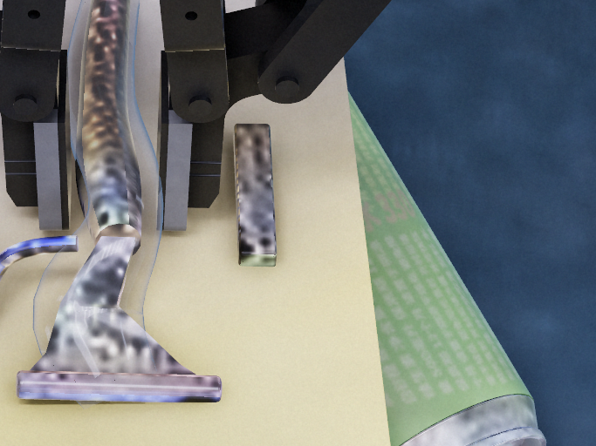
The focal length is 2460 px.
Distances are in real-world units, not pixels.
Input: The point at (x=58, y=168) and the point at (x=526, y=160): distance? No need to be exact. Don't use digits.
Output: twenty-one centimetres
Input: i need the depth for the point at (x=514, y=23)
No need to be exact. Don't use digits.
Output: seventy-two centimetres
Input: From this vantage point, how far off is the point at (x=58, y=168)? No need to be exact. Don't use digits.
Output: fifty-three centimetres
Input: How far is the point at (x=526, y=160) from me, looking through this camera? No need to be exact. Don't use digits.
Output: seventy centimetres
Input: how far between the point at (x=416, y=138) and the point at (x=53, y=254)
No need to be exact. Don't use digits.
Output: eighteen centimetres
